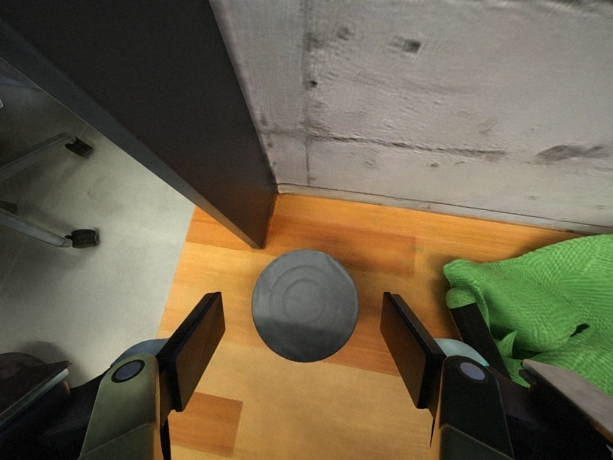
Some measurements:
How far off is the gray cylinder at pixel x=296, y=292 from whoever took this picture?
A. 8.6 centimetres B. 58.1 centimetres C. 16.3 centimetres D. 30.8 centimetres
A.
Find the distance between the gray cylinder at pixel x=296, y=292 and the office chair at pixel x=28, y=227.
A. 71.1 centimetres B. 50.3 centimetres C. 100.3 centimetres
C.
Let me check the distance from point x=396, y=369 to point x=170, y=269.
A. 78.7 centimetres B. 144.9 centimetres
A.
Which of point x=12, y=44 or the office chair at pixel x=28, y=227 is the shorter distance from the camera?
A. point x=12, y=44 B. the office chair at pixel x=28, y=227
A.
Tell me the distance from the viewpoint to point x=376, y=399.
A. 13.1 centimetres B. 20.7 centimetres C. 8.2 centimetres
A.
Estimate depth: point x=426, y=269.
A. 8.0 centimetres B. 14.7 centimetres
B.
